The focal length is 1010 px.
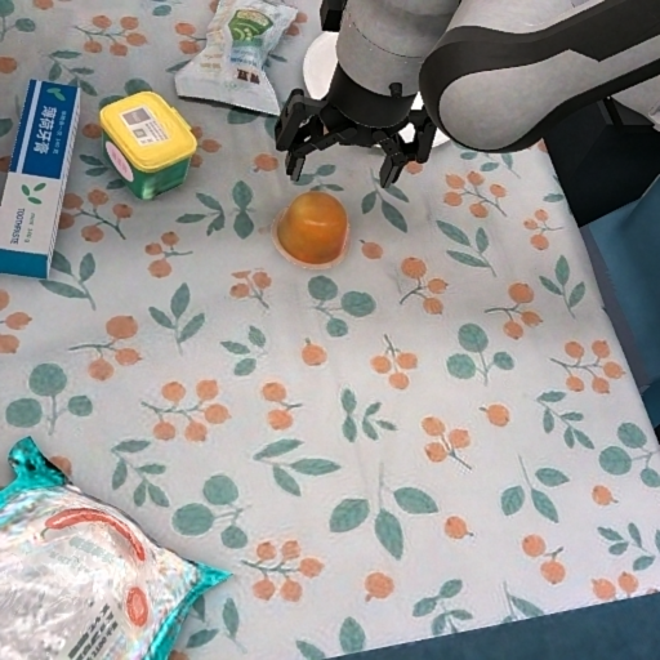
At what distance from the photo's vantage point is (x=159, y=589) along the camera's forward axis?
2.700ft

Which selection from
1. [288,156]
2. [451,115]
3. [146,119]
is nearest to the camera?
[451,115]

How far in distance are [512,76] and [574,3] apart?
107 mm

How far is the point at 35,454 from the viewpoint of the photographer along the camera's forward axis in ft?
2.85

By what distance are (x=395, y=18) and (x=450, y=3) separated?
0.145 feet

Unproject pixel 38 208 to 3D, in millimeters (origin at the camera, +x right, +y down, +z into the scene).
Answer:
(-279, -116, 967)

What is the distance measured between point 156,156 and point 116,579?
424mm

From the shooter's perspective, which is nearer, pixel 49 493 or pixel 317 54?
pixel 49 493

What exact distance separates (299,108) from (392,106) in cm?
8.5

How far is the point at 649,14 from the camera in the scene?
633 millimetres

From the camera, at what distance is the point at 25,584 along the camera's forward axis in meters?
0.79

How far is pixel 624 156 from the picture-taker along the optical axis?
135.8 centimetres

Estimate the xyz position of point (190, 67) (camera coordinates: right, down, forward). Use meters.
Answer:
(-0.159, -0.298, 1.151)

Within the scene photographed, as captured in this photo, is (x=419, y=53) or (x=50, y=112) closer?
(x=419, y=53)

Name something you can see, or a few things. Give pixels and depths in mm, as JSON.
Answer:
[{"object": "green tub", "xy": [148, 184], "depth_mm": 1028}, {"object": "amber jelly", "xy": [324, 223], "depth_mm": 1031}]

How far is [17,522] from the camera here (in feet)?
2.68

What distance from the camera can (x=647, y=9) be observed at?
0.63 meters

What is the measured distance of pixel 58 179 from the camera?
990mm
